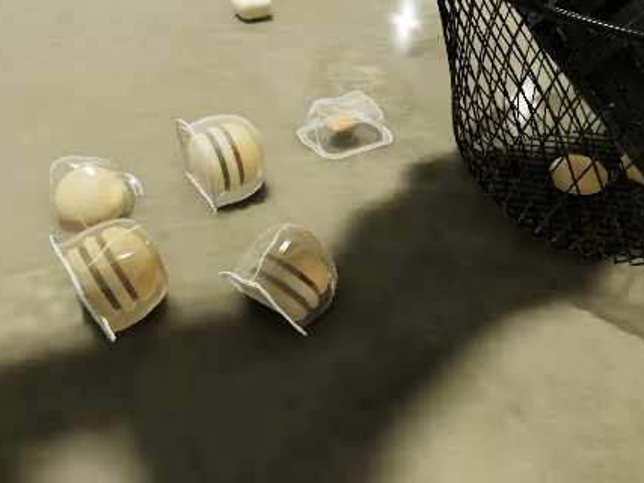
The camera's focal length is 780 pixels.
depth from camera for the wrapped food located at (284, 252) The depth is 10.7 inches.
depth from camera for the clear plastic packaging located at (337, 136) That's 14.1 inches.
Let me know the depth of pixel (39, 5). It's 19.6 inches away.
